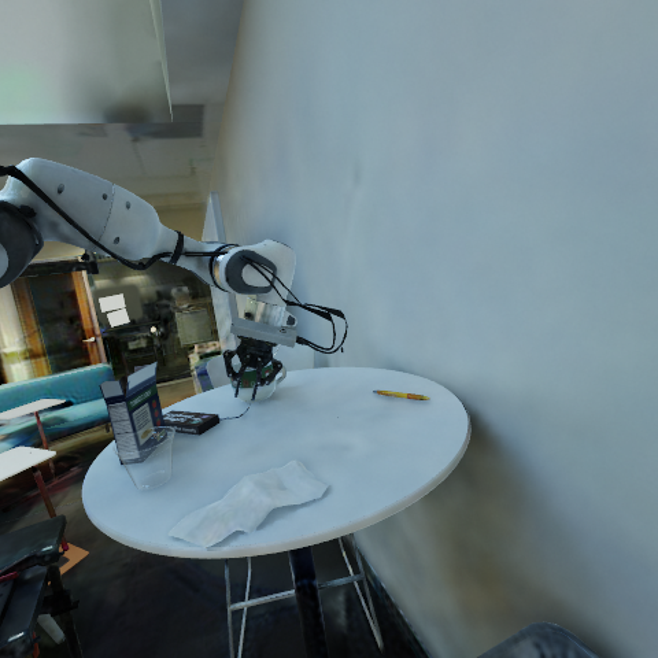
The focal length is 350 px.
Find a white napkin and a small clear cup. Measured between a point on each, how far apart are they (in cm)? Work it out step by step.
White napkin: at (267, 488), depth ≈ 47.4 cm
Small clear cup: at (139, 462), depth ≈ 54.2 cm
Offset across the image ≈ 20.5 cm
Depth offset = 54.2 - 47.4 = 6.8 cm
Total distance = √(offset across the image² + depth offset²) = √(20.5² + 6.8²) = 21.6 cm
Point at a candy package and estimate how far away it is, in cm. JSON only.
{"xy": [198, 420], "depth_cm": 77.9}
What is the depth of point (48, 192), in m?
0.46
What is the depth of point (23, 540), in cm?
75.1
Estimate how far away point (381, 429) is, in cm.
65.0
